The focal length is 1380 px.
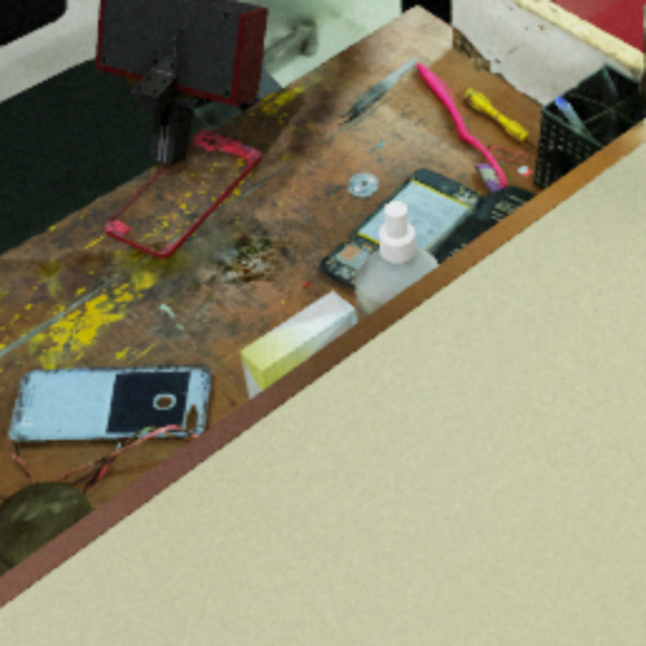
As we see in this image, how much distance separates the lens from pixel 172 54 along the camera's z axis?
1229 mm

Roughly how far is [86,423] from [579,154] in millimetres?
470

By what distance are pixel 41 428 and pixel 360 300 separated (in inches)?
11.02

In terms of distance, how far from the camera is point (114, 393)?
111.9cm

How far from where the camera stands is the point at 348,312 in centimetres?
98.9

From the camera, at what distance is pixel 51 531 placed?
0.998m

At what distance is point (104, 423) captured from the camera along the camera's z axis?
1099 millimetres

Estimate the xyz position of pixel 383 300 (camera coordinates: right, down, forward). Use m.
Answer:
(0.044, -0.017, 1.009)

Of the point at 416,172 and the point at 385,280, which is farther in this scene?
the point at 416,172

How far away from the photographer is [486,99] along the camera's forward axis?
1322 millimetres

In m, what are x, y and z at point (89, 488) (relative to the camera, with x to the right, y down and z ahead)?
(-0.179, 0.127, 1.067)

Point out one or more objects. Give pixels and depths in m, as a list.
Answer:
- phone back cover (101, 413): 1.106 m
- pink toothbrush (501, 182): 1.251 m

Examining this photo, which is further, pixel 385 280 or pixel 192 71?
pixel 192 71

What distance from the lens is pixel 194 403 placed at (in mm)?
1106

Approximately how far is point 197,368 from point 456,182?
11.98 inches

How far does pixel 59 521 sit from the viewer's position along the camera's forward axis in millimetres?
1003

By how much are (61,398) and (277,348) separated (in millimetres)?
236
